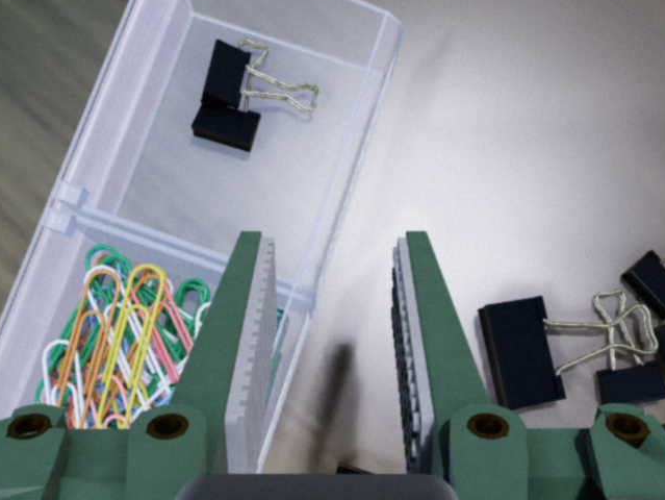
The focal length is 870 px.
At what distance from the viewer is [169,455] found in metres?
0.120

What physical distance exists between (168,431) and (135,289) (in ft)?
0.412

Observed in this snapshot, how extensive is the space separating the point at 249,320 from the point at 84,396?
99mm

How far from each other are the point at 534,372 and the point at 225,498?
0.209 m

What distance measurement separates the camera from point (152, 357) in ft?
0.795

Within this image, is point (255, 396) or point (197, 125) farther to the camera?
point (197, 125)

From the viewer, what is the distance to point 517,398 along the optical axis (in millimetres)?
259

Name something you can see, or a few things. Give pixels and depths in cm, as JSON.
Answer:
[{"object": "white paper clip", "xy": [81, 401], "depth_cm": 24.0}, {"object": "orange paper clip", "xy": [99, 342], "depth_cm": 24.1}]

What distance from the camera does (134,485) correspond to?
114 millimetres

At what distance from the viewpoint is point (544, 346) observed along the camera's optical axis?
26.7 centimetres

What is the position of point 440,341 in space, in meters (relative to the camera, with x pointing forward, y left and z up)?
(0.154, -0.019, -0.016)

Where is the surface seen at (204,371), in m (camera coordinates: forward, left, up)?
(0.146, 0.022, -0.020)

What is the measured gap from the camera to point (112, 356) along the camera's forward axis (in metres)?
0.241

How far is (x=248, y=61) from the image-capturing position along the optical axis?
0.277 metres

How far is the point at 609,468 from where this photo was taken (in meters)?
0.118

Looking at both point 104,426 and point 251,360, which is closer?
point 251,360

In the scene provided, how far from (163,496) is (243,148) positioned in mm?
177

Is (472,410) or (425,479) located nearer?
(425,479)
